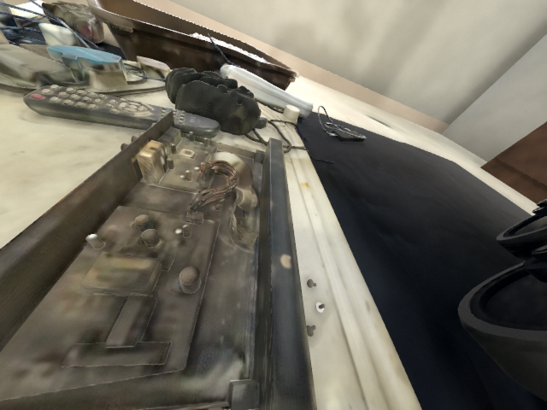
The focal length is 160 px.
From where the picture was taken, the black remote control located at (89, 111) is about 18 centimeters away.
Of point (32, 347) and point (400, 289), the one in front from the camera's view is point (32, 347).
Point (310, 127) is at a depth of 53 centimeters.
